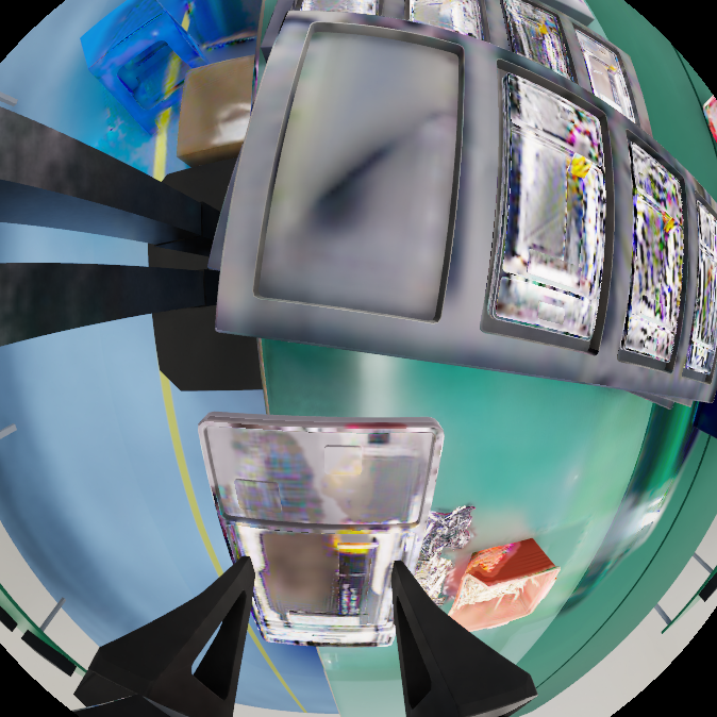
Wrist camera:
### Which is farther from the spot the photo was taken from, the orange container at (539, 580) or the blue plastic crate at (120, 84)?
the blue plastic crate

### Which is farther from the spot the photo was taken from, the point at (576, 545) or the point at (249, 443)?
the point at (576, 545)

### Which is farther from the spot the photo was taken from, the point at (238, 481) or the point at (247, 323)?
the point at (247, 323)

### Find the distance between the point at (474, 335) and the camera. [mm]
141 millimeters

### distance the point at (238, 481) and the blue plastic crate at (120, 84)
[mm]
1180 millimeters

